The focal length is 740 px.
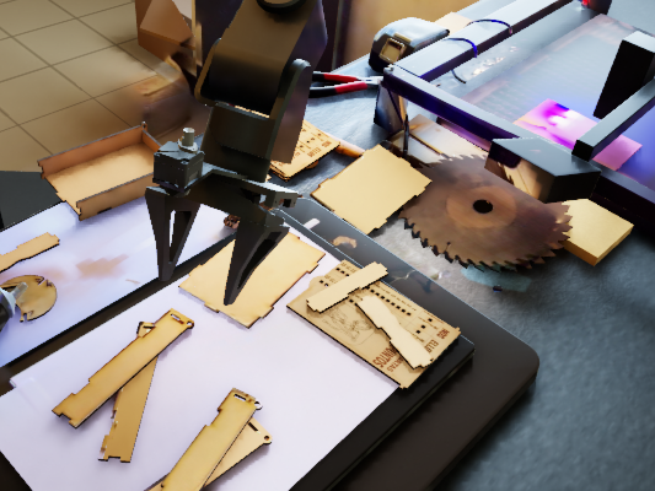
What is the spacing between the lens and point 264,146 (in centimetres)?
54.9

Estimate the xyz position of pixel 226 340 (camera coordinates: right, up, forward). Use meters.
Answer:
(-0.085, -0.081, 0.625)

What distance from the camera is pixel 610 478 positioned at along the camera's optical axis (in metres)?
0.60

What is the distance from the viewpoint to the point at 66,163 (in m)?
0.82

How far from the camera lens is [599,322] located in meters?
0.73

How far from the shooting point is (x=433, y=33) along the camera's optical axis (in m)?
1.05

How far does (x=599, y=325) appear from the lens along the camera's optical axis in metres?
0.72

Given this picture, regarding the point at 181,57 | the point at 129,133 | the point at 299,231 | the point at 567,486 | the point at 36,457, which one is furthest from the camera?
the point at 181,57

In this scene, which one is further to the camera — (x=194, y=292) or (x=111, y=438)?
(x=194, y=292)

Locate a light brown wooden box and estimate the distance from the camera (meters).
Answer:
(118, 158), 0.842 meters

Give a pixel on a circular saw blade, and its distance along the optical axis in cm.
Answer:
[436,219], 81.4 cm

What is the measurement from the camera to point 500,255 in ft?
2.55

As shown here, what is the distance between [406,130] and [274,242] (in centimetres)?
37.2

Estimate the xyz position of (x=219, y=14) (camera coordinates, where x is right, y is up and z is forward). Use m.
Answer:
(-0.264, 0.565, 1.798)

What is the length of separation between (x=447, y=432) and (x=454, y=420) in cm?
1.4

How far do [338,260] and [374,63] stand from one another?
0.44m

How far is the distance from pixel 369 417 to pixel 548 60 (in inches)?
28.19

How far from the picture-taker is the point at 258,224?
1.795ft

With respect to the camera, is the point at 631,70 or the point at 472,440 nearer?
the point at 472,440

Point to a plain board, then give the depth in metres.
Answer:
(393, 178), 0.842 metres
